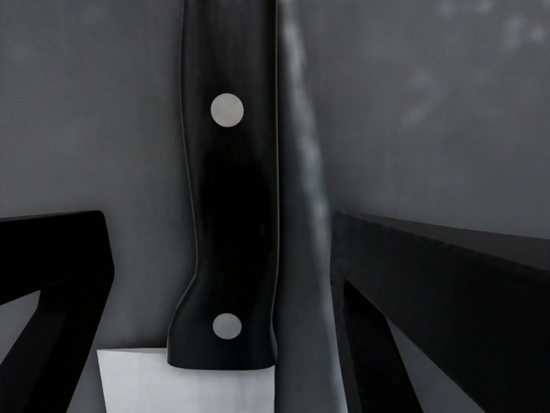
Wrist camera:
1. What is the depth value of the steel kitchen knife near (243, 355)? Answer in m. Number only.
0.092
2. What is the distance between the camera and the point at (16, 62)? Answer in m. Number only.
0.093
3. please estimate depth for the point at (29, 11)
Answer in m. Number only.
0.090
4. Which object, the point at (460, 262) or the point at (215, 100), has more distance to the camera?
point at (215, 100)
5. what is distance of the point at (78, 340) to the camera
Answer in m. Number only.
0.064
